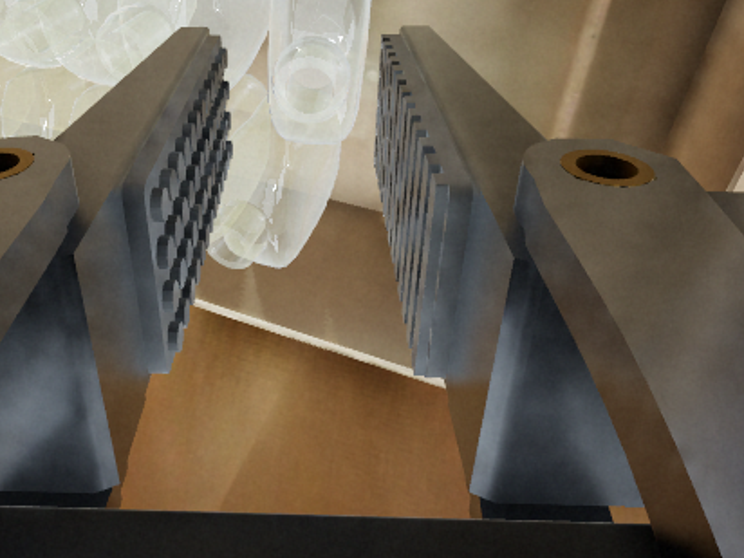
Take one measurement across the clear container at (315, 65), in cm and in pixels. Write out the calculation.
Real size ≈ 1.7 cm
Opposite edges: (269, 28), (368, 36)
Apparent size = √((368 - 269)² + (36 - 28)²) = 99 px
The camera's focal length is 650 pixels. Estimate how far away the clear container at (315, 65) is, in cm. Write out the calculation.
Distance = focal length · real size / apparent size = 650 · 1.7 / 99 = 11.2 cm
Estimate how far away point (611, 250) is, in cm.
3.6
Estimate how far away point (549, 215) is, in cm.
3.9
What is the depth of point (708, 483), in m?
0.02
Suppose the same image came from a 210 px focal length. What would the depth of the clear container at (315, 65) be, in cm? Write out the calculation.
Distance = focal length · real size / apparent size = 210 · 1.7 / 99 = 3.6 cm
